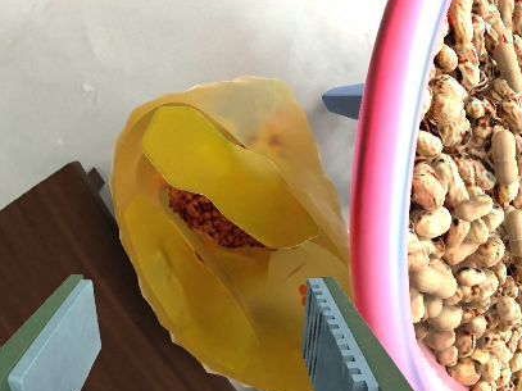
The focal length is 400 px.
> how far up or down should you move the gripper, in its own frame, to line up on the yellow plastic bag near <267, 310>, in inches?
7.2in down
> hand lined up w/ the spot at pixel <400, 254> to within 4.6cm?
no
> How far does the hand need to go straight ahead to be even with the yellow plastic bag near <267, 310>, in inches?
about 12.7in
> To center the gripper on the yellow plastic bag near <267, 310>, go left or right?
right
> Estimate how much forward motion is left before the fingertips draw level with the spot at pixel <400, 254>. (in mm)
about 37mm
